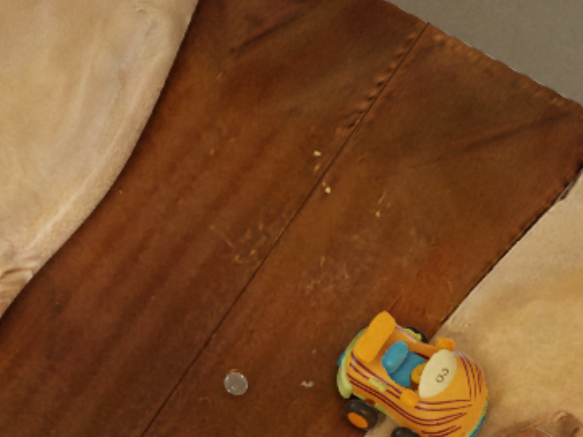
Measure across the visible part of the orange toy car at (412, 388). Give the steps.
Actual size ≈ 12.5 cm
Endpoints: (346, 348), (479, 428)
Size in pixels = √((479 - 346)² + (428 - 348)²) = 155 px
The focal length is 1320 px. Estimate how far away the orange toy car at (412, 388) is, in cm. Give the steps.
Depth = focal length × actual size / size in pixels = 1320 × 12.5 / 155 = 106.5 cm
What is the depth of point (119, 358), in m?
1.113
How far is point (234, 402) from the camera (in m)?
1.103
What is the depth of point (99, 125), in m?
1.171
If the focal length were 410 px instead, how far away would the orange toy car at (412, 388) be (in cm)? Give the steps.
Depth = focal length × actual size / size in pixels = 410 × 12.5 / 155 = 33.1 cm
